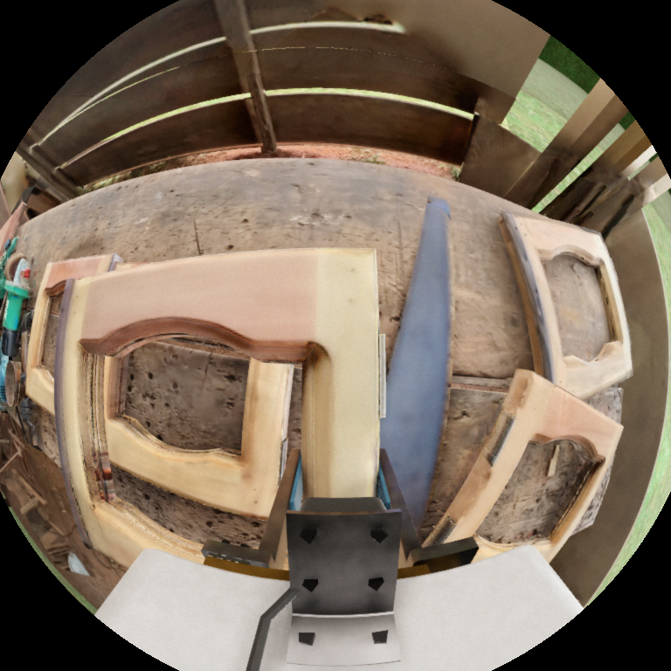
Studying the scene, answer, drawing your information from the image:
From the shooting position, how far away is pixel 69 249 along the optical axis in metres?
0.313

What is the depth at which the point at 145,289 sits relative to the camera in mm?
151

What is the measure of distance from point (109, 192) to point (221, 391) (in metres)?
0.520

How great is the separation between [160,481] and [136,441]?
0.194 ft

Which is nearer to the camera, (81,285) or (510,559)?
(510,559)

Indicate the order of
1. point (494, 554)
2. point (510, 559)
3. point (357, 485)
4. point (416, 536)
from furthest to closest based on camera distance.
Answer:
1. point (494, 554)
2. point (357, 485)
3. point (416, 536)
4. point (510, 559)

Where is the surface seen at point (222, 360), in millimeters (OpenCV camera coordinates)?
(-133, 29, 280)

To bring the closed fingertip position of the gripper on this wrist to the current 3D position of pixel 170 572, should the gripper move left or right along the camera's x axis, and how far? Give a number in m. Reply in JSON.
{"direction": "left", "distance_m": 0.055}

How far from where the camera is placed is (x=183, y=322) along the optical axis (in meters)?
0.150

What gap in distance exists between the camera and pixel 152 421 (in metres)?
0.265

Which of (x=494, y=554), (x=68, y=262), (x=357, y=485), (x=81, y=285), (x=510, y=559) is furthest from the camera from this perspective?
(x=68, y=262)

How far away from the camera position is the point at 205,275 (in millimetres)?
152

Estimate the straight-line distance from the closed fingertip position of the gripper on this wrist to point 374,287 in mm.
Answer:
117

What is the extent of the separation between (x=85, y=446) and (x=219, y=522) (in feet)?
0.642

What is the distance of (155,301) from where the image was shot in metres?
0.149

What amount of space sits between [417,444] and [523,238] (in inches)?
12.58

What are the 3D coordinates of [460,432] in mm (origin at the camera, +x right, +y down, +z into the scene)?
(150, 116, 267)

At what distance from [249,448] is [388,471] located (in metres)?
0.165

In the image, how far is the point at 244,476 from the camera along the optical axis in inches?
9.14

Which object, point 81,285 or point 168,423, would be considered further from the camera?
point 168,423

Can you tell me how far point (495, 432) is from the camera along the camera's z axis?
0.727 ft

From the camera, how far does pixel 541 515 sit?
238 millimetres

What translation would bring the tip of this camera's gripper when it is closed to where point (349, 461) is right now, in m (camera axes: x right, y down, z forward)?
(0.006, -0.013, -0.025)

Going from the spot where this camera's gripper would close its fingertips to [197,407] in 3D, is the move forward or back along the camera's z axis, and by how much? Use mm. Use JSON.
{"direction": "forward", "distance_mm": 111}

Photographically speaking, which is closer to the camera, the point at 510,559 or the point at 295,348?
the point at 510,559

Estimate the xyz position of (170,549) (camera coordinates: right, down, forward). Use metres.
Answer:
(-0.137, 0.178, 0.126)

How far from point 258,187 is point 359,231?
168 millimetres
